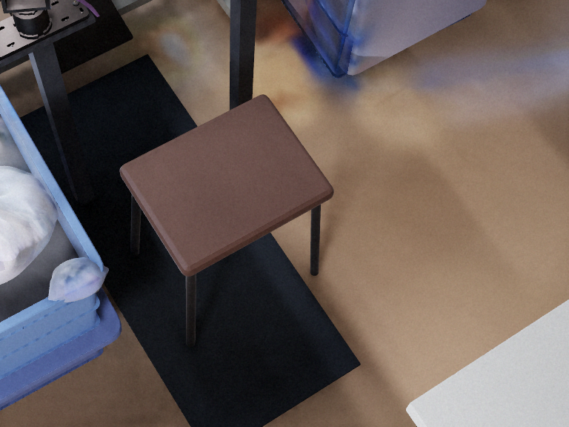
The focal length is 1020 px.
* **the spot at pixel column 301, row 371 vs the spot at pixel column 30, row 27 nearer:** spot at pixel column 30, row 27
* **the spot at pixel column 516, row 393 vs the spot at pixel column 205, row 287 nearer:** spot at pixel column 516, row 393
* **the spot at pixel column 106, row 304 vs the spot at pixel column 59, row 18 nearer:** spot at pixel column 59, row 18
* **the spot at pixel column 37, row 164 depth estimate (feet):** 6.5
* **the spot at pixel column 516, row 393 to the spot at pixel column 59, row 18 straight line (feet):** 3.4
